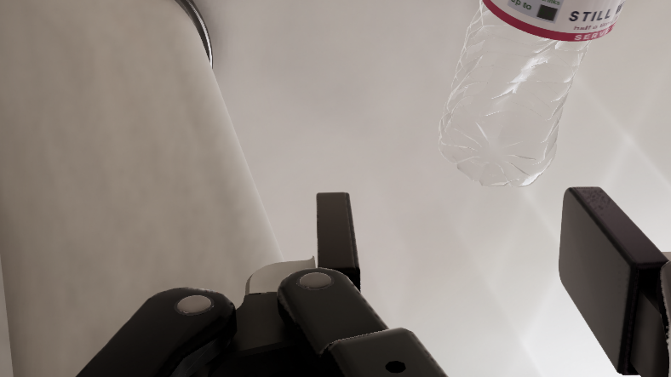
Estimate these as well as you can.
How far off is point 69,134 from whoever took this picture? That's 8.9 in.
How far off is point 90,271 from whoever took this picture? That's 7.6 in.
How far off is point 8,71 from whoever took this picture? That's 9.7 in.
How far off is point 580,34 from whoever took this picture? That's 13.5 in.
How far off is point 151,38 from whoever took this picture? That's 11.0 in.
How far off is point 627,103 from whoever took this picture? That's 19.2 in.
